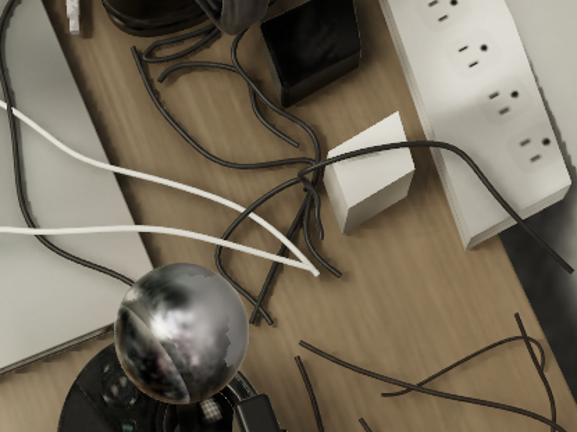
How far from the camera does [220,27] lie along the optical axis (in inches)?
42.83

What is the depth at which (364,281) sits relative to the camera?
110.3 centimetres

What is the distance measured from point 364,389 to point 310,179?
0.145m

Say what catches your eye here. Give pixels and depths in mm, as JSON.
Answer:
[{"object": "power supply", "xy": [314, 43], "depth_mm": 1121}, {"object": "black cables", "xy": [255, 88], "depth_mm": 1127}, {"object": "white cable", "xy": [129, 228], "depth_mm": 1037}]

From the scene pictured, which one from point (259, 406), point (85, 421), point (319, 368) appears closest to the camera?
point (259, 406)

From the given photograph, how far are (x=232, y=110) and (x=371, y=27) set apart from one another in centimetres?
11.3

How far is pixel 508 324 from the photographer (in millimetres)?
1097

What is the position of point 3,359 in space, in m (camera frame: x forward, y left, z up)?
(1.060, 0.178, -0.089)

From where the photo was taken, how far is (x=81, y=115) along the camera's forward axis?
111.5cm

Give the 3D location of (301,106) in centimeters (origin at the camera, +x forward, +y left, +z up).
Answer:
(114.2, -0.8, 7.3)

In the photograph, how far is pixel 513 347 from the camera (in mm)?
1092

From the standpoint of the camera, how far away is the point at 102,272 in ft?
3.545

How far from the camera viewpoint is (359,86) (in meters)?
1.148

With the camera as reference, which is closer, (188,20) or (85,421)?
(85,421)

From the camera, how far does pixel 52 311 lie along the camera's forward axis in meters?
1.071

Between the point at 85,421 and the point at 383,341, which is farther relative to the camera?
the point at 383,341

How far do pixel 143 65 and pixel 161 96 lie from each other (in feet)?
0.084

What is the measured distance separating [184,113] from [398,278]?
181 millimetres
